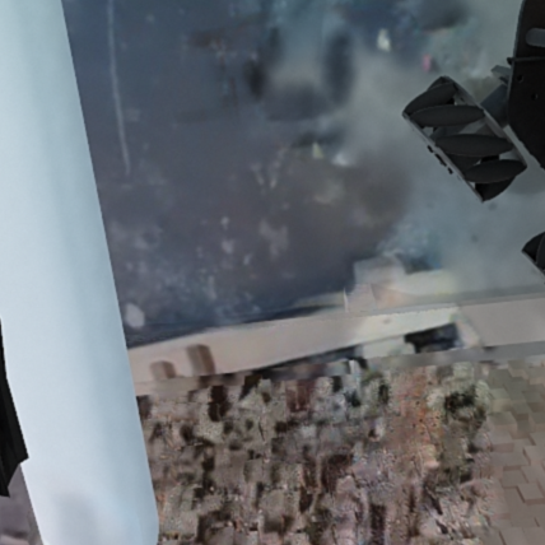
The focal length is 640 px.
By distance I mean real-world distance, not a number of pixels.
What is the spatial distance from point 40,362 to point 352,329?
87.0 centimetres

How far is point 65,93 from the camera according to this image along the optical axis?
0.136 metres

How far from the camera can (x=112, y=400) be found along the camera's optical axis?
0.530 feet

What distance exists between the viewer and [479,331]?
1.004m

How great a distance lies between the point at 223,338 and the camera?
100.3cm

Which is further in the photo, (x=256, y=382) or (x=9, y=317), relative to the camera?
(x=256, y=382)

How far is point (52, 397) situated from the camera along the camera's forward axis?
0.509ft

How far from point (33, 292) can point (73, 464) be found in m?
0.048

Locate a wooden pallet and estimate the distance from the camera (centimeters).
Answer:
(217, 346), 100.9 centimeters

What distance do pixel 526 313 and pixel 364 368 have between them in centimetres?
26.7

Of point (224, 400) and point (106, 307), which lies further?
point (224, 400)

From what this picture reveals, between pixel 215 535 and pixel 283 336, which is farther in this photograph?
pixel 283 336

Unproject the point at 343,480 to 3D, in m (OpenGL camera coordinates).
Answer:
(0.086, -0.254, -0.784)

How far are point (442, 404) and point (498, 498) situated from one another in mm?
182

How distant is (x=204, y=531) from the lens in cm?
73.6

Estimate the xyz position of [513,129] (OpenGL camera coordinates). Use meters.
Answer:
(0.324, 0.193, -0.855)

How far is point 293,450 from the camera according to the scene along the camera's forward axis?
87.9 centimetres

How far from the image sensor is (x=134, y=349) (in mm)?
1009
